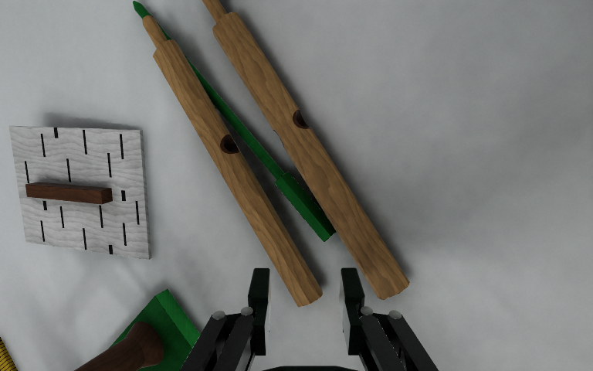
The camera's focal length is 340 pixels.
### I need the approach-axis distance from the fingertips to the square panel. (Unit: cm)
10.1 centimetres

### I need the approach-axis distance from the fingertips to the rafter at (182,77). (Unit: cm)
7.8 centimetres

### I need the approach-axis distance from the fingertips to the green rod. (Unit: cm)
3.8 centimetres

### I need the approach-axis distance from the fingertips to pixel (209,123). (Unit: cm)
6.7 centimetres

